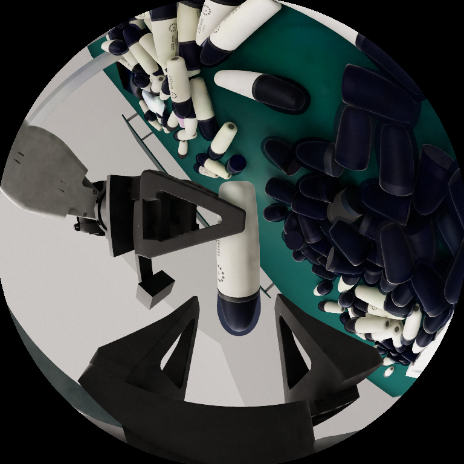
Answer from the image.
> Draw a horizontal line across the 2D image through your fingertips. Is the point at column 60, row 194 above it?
Yes.
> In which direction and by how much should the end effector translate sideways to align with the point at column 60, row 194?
Left: 195 mm.
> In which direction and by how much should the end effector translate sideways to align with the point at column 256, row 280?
Right: 15 mm.
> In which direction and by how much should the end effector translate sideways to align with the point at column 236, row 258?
Left: 1 mm.
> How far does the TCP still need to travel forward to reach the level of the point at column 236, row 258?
~18 mm.
